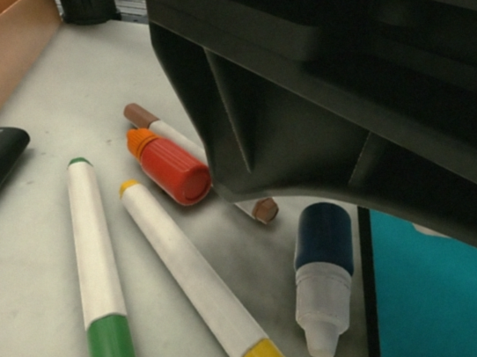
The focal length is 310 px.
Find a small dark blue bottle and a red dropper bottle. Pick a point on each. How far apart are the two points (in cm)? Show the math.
Small dark blue bottle: pixel (318, 255), depth ≈ 10.5 cm
Red dropper bottle: pixel (178, 164), depth ≈ 13.8 cm
Difference across the image ≈ 6.3 cm
Depth difference = 13.8 - 10.5 = 3.3 cm
Straight-line distance = sqrt(difference across the image^2 + depth difference^2) = sqrt(6.3^2 + 3.3^2) = 7.1 cm
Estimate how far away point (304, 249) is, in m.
0.109
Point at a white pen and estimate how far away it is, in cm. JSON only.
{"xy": [94, 252], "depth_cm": 11.4}
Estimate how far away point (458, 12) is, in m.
0.043
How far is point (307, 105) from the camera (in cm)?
7.3
